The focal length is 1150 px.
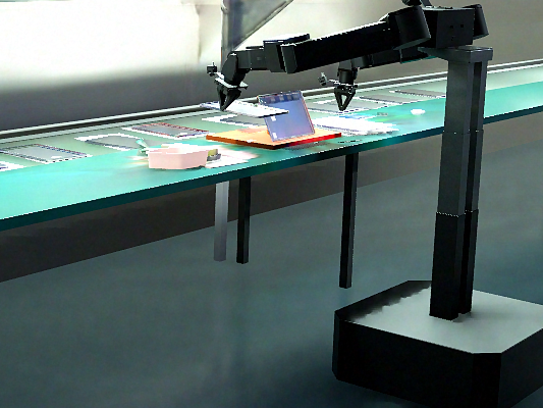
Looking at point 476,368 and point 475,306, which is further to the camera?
point 475,306

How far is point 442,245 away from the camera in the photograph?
3712 mm

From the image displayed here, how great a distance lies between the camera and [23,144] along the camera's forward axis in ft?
12.84

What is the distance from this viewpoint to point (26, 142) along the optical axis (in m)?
3.96

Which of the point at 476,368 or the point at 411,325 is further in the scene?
the point at 411,325

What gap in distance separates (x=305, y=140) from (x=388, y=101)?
1425 millimetres

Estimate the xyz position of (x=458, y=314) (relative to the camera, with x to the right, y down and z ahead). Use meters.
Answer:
(0.623, 0.368, 3.805)

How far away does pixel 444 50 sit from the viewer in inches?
141.41

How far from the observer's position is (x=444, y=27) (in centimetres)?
358.3

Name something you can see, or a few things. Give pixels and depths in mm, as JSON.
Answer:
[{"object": "orange board", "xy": [230, 138], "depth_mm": 3974}, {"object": "white sheet", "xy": [354, 122], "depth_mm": 4404}, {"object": "white flat panel", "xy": [249, 107], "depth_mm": 3830}, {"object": "pink container", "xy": [189, 159], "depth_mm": 3487}]

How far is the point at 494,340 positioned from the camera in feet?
11.70

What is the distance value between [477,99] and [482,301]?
2.415ft

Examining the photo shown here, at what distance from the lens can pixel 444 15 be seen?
11.718 feet

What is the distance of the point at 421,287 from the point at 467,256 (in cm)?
37.1

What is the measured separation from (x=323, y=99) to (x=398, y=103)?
35.6cm

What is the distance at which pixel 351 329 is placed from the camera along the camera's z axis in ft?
12.13

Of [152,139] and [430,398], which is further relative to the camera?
[152,139]

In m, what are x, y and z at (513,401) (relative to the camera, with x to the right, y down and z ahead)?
(0.761, 0.619, 3.591)
